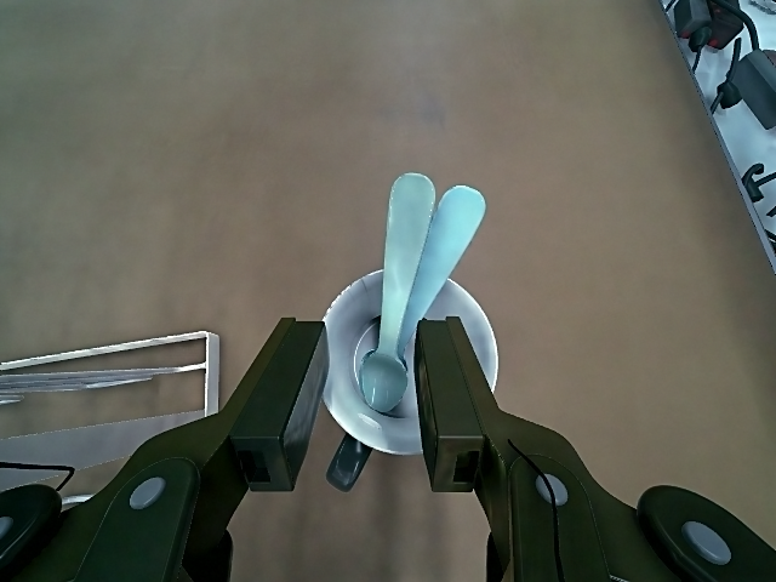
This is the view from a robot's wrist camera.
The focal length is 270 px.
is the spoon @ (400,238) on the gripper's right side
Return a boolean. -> true
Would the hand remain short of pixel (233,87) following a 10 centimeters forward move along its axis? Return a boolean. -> true
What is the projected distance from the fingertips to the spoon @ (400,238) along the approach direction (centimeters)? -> 5.2
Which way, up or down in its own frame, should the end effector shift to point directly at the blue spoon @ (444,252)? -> up
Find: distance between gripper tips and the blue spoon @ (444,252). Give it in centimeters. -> 6.4
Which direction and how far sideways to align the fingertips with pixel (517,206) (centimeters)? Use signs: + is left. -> -13.2
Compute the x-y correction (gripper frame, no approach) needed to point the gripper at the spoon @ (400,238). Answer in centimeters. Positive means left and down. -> (-1.2, -2.5)
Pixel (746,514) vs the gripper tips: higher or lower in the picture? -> lower
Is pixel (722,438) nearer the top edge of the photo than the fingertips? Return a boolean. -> false
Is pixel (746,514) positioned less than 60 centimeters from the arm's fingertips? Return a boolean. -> true
